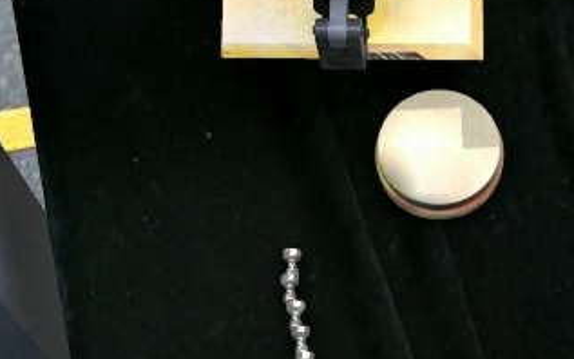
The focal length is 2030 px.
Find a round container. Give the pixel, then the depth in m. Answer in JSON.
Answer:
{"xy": [419, 211], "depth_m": 1.202}

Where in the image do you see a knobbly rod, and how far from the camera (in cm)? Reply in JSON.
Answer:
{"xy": [301, 332], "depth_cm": 118.8}

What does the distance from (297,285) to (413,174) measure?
95 mm

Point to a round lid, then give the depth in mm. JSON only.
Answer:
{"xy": [422, 147], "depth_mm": 1201}

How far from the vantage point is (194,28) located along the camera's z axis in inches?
49.95

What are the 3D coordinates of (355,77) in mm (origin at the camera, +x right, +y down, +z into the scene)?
(42, -63, 1248)

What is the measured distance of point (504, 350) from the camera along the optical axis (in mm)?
1184

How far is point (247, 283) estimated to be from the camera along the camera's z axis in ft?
3.97

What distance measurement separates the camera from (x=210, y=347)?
3.940 ft

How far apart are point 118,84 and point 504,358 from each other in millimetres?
293

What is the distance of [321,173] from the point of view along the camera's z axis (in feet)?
4.03

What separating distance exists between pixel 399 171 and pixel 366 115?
0.06 meters

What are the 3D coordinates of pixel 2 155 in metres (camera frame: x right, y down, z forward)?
(-0.198, -0.017, 1.407)

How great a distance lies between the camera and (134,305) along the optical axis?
47.78 inches

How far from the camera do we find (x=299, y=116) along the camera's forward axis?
1.24 meters

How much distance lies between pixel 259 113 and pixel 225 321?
13.3 cm

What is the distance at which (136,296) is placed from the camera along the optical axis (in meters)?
1.22
